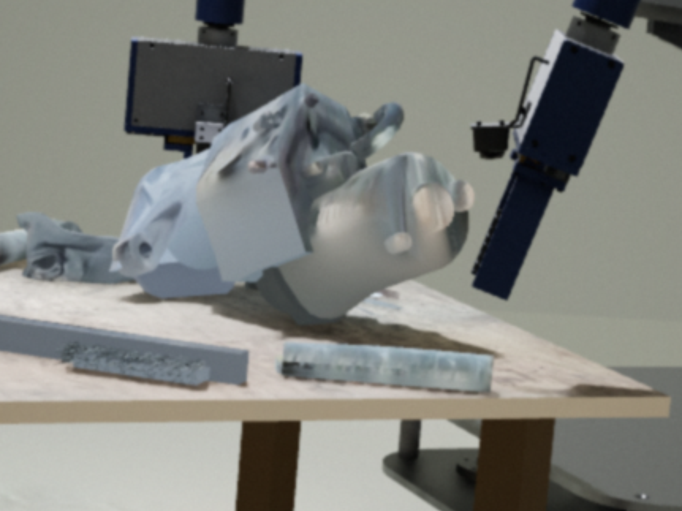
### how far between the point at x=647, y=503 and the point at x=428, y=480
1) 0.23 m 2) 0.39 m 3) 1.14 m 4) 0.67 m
2

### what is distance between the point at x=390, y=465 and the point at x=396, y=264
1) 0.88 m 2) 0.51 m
2

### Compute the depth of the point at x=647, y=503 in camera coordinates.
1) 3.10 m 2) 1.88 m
2

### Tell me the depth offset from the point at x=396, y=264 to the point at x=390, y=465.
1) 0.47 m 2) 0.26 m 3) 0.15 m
1

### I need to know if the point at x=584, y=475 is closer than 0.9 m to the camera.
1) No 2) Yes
1

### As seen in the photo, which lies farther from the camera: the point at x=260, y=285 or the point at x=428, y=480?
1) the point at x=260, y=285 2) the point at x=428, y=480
2

